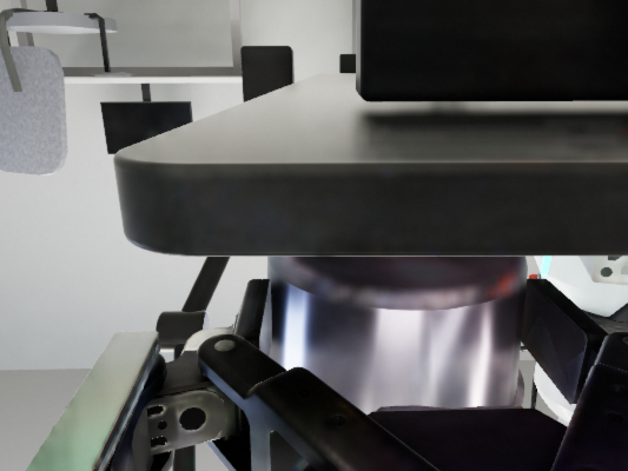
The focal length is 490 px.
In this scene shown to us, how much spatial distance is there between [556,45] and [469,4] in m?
0.029

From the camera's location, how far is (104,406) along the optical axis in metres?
0.086

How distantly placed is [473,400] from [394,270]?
44 mm

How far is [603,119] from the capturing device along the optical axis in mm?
138

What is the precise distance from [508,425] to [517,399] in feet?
0.255

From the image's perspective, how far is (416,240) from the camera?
81 millimetres

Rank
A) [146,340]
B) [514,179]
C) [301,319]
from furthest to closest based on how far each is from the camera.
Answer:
[301,319]
[146,340]
[514,179]

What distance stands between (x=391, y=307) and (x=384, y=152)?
0.174 feet

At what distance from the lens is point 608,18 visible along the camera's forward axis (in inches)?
5.57

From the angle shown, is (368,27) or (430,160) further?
(368,27)

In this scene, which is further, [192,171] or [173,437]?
[173,437]

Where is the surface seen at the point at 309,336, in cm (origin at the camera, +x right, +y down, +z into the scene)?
(-0.1, 2.9, 14.1)

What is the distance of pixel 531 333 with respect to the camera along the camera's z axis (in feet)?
0.495

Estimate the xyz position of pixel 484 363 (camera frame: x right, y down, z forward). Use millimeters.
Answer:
(48, 36, 137)

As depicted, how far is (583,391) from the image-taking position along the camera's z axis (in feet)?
0.296

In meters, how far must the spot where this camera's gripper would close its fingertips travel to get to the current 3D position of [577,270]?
0.305

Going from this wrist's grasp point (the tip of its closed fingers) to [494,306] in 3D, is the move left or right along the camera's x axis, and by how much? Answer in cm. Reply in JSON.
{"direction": "right", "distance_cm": 2.3}

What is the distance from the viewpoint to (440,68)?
148 millimetres

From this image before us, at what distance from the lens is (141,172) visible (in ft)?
0.265

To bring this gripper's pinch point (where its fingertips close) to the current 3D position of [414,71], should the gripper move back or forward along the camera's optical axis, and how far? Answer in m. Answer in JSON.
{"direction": "back", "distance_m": 0.021}

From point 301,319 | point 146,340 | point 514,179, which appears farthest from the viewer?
point 301,319

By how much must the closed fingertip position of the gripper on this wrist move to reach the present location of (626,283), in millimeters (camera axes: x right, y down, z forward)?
(95, 0, 18)

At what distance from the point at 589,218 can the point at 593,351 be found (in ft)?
0.192

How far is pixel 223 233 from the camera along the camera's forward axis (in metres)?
0.082

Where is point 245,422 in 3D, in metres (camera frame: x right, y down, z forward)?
(-0.016, 0.044, 0.115)

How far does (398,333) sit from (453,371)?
20 millimetres

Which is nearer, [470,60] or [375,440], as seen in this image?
[375,440]
